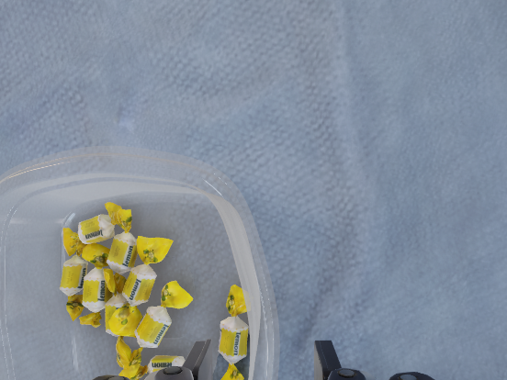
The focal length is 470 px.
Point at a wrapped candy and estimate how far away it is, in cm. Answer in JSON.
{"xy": [234, 343], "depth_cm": 26.0}
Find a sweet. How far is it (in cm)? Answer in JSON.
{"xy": [95, 228], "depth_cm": 28.2}
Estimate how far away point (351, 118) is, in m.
0.250
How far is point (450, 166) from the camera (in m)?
0.242
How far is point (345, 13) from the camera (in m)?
0.250
